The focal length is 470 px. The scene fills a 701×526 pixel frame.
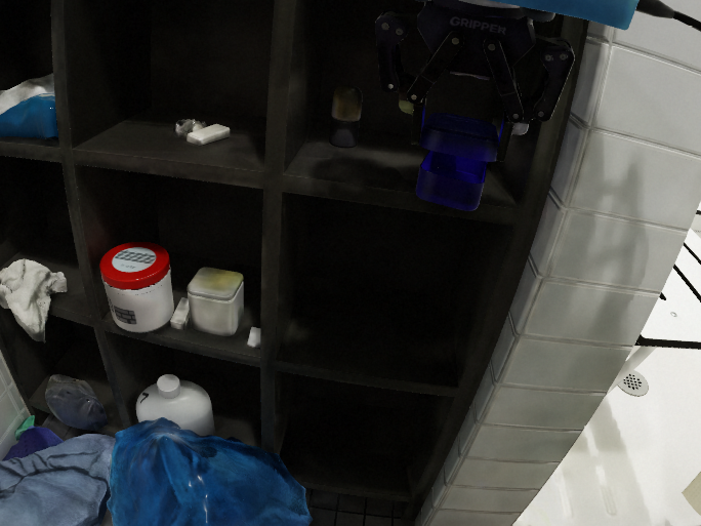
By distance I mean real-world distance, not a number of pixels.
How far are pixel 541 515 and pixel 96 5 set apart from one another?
3.591 feet

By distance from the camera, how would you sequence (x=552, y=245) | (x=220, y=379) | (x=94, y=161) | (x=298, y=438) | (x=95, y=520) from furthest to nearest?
(x=220, y=379) → (x=298, y=438) → (x=95, y=520) → (x=94, y=161) → (x=552, y=245)

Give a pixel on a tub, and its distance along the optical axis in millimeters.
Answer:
(146, 308), 561 millimeters

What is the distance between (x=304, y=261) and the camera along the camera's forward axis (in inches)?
28.42

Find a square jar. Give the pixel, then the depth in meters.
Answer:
[223,306], 0.570 meters

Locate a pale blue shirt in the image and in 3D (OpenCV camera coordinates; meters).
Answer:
(70, 489), at (-0.452, 0.383, 0.614)

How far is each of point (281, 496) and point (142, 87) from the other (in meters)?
0.630

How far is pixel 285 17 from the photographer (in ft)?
1.200

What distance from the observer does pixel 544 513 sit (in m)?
0.787

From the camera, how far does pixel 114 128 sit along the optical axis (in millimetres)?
524

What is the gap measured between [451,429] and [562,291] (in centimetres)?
28.0

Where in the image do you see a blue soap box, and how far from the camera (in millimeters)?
(440,127), 352 millimeters

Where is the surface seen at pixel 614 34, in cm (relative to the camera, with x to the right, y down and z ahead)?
(21.6, -17.9, 30.5)

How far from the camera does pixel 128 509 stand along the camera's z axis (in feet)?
1.888

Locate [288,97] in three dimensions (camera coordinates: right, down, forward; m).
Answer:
(-0.057, -0.150, 0.407)

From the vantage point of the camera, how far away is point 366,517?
769 millimetres

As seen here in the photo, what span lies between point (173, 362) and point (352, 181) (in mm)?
635

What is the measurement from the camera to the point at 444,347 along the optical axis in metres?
0.636

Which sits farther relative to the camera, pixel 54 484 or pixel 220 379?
pixel 220 379

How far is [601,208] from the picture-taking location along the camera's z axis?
38.4 centimetres

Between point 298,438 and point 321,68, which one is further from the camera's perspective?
point 298,438
